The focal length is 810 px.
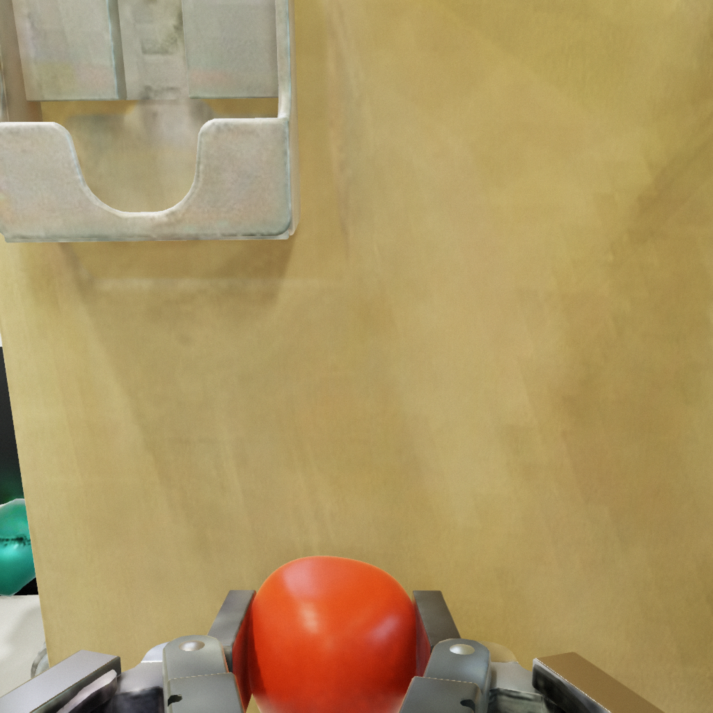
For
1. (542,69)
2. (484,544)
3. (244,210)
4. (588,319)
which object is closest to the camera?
(244,210)

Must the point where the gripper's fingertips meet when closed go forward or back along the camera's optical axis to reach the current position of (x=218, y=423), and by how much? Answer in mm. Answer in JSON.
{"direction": "forward", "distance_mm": 36}

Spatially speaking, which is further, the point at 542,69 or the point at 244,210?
the point at 542,69

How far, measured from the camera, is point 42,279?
0.223 meters

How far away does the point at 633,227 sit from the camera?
22.1 cm

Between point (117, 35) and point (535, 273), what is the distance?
12.4 cm

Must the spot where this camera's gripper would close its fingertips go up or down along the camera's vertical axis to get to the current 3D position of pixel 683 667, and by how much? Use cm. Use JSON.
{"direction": "down", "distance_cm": 3.3}

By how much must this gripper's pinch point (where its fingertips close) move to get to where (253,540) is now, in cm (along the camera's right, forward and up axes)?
(-2.6, 4.8, 1.2)

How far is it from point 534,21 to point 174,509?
0.169 metres

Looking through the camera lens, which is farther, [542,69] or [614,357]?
[614,357]

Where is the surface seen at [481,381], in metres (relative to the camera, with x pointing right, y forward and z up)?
(0.036, 0.235, -0.007)

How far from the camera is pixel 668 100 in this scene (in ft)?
0.691

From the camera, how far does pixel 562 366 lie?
233mm

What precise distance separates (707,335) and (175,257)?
150 millimetres

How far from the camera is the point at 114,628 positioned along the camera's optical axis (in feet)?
0.851

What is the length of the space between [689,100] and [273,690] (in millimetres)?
176

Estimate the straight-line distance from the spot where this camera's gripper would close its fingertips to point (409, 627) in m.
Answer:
0.027

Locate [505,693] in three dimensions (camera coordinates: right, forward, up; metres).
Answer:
(0.027, 0.150, -0.062)

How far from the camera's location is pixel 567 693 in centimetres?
14.2

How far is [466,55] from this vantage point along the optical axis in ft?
0.677

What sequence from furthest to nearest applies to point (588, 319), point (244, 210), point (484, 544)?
point (484, 544) → point (588, 319) → point (244, 210)

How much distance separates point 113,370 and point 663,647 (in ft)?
0.633

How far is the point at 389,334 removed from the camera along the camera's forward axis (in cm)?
23.0

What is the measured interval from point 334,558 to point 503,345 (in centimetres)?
7.8

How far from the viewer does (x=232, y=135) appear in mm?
180

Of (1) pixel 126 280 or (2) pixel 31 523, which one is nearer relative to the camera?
(1) pixel 126 280

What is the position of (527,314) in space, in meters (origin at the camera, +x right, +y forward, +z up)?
(0.048, 0.228, 0.012)
